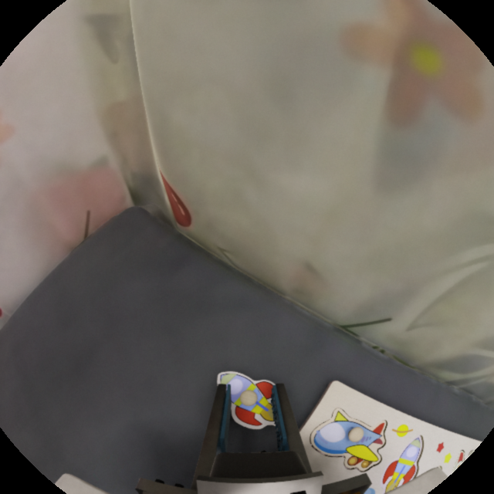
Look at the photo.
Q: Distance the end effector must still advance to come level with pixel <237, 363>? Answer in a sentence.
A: Looking down the gripper's axis, the fingertips are behind pixel <237, 363> by 3.5 cm.
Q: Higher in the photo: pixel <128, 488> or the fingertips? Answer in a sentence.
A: In the photo, the fingertips appear higher than pixel <128, 488>.
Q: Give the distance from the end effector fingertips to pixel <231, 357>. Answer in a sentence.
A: The gap from the gripper tips to pixel <231, 357> is around 4.4 cm.
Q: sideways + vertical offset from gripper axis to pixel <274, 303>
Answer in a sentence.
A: For a straight-on approach to pixel <274, 303>, shift the end effector 2.4 cm right and 5.2 cm up.
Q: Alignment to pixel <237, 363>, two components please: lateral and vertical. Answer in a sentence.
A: Getting the TCP in line with pixel <237, 363> takes 1.1 cm left and 0.7 cm up.
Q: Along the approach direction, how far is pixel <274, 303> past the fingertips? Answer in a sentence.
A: The remaining forward travel before the fingers are even with pixel <274, 303> is 7.3 cm.
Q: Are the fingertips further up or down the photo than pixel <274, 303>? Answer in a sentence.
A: The fingertips are further down in the photo.
